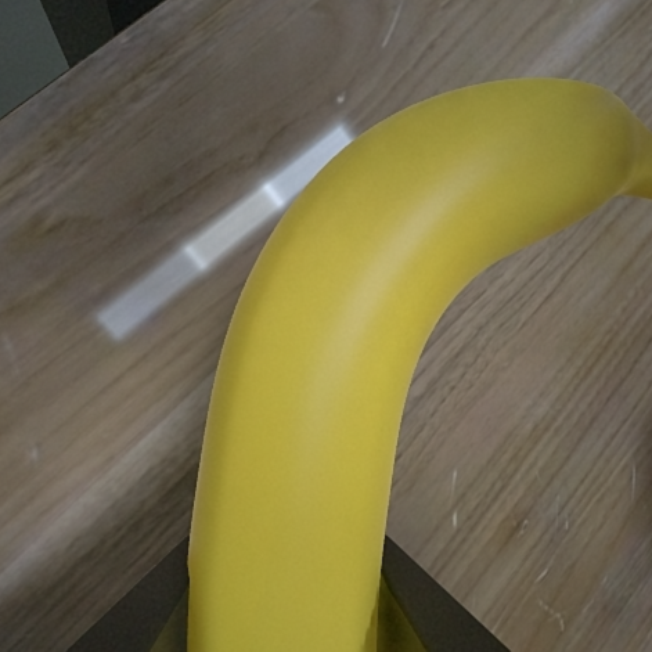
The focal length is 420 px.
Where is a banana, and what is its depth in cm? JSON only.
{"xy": [320, 321], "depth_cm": 6.1}
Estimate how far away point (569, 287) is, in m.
0.194
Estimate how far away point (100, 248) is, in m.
0.147
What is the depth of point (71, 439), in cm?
14.4
